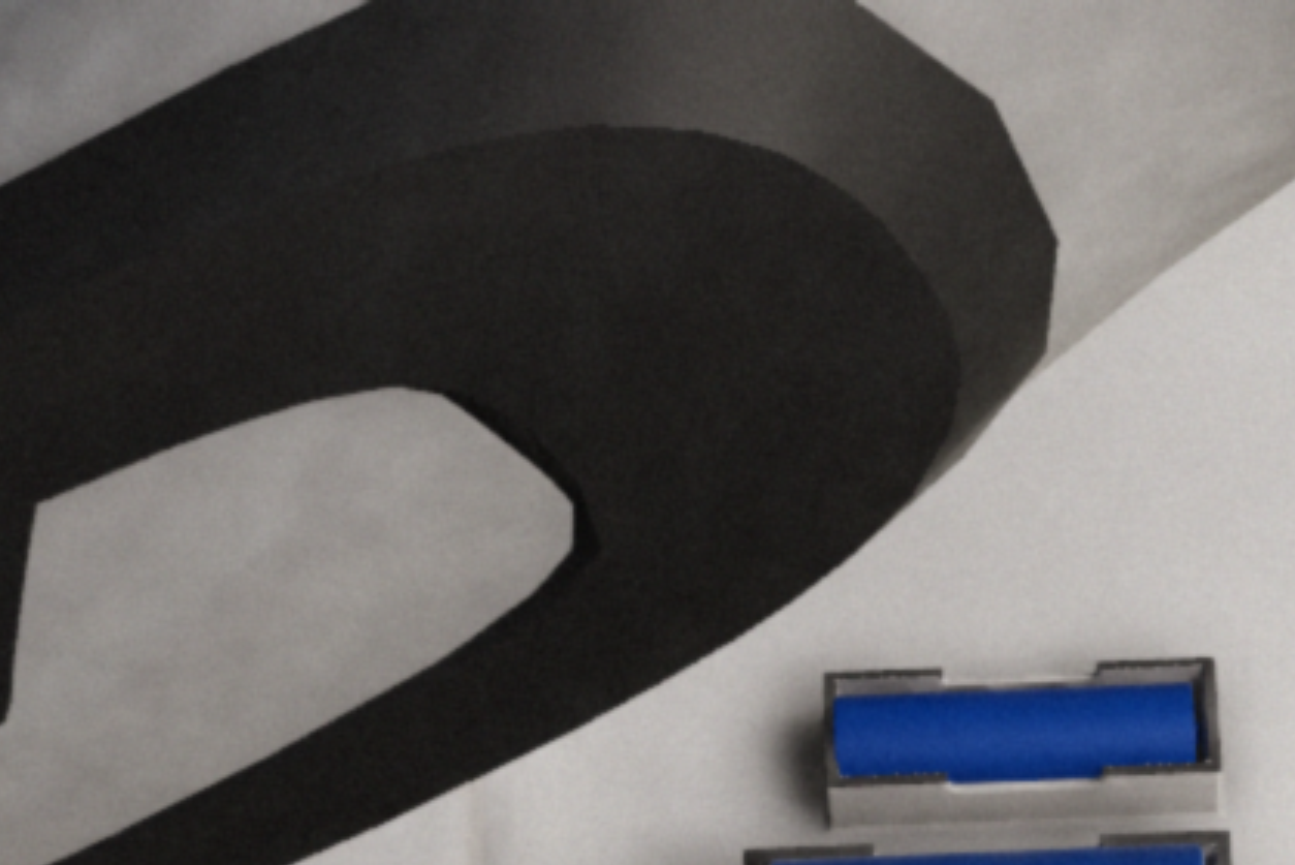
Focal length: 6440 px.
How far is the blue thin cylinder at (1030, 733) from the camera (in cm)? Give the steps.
Actual size ≈ 5.0 cm
Opposite edges: (833, 742), (1198, 727)
Size in pixels = √((1198 - 833)² + (742 - 727)²) = 365 px
Depth = focal length × actual size / size in pixels = 6440 × 5.0 / 365 = 88.2 cm
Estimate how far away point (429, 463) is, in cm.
43.9
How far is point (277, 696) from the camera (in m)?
0.456
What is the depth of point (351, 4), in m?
0.426
